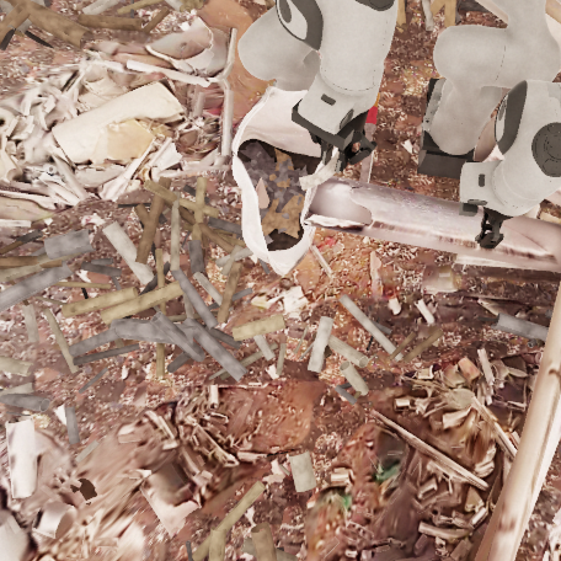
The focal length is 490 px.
Is point (554, 32) less than 2000 millimetres from the camera? Yes or no?
yes
point (356, 129) further than 1200 millimetres from cam
Yes or no?
no
Estimate the depth separation of point (116, 111) relative to point (311, 149).
about 210 millimetres
Tell me which of point (290, 52) and point (233, 300) sits nearer to the lens.
point (290, 52)
